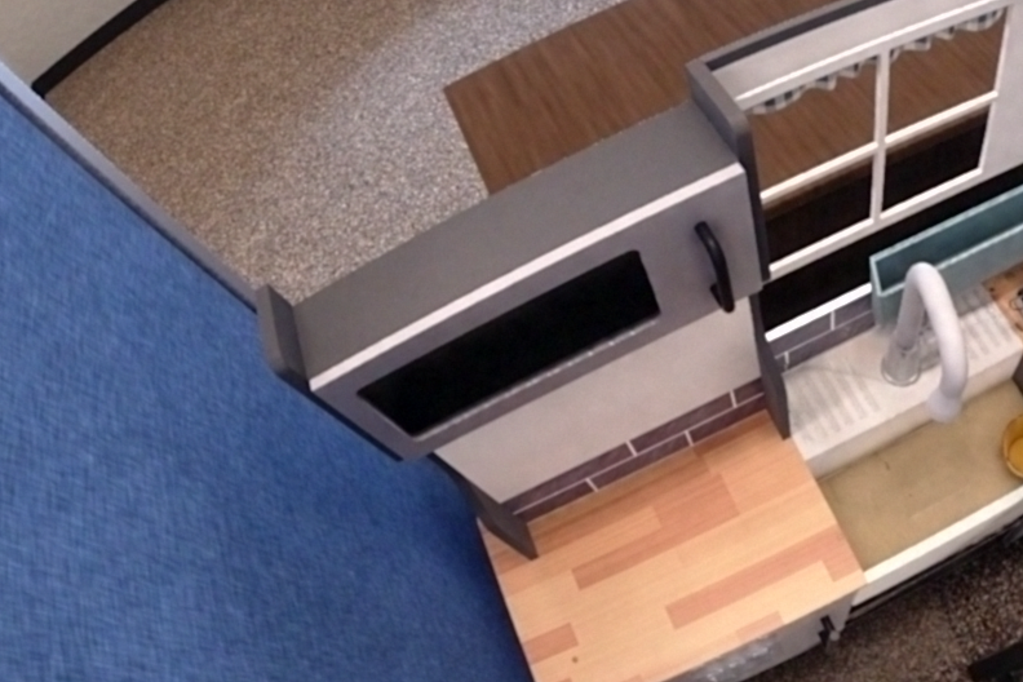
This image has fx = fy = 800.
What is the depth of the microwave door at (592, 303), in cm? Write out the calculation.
Real span ≈ 32.2 cm
Opposite edges: (347, 418), (754, 228)
Apparent span = sqrt((754 - 347)^2 + (418 - 228)^2) = 449 px
Depth = focal length * real span / apparent span = 800 * 32.2 / 449 = 57.4 cm
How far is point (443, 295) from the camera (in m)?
0.515
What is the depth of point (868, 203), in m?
0.964
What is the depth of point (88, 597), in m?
0.345
